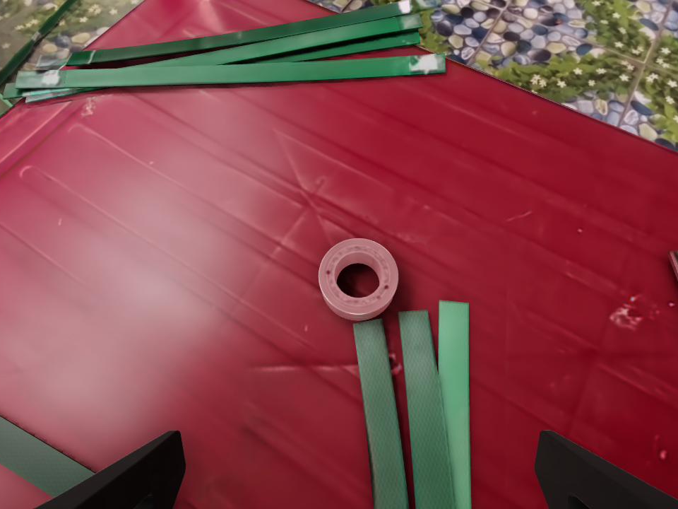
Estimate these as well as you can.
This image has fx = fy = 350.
Question: how much deeper in the frame is the green strip near x=107, y=78 than pixel x=675, y=507
Answer: 0.193 m

Question: How far is the tape roll near x=348, y=255 from where the picture was taken?
Answer: 0.184 m

Question: In this picture, how far from the camera is pixel x=8, y=449?
Answer: 0.171 m

Question: What's the straight distance from pixel x=32, y=92 over to pixel x=8, y=449?
Answer: 0.226 m

Question: At what distance from the camera does pixel x=419, y=453 appear?
Answer: 0.161 m

